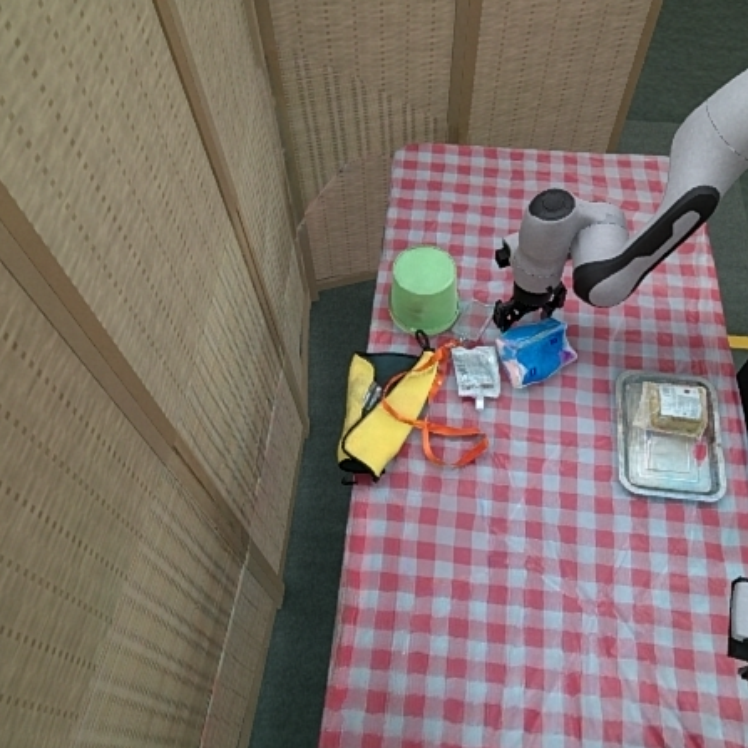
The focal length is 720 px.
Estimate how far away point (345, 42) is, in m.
1.649
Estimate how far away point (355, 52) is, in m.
1.676
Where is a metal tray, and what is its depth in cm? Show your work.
Pixel: (645, 471)
Endpoints: (617, 435), (721, 435)
Size in the image = 721 − 617 = 104 px
Physical size ≈ 18.9 cm
Distance = focal length × physical size ÷ size in the image = 720 × 18.9 ÷ 104 = 130.8 cm
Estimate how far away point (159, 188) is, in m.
1.016
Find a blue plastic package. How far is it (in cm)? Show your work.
Pixel: (522, 358)
Endpoints: (502, 363), (567, 341)
Size in the image = √((567 − 502)² + (363 − 341)²) = 69 px
Physical size ≈ 13.1 cm
Distance = focal length × physical size ÷ size in the image = 720 × 13.1 ÷ 69 = 136.7 cm
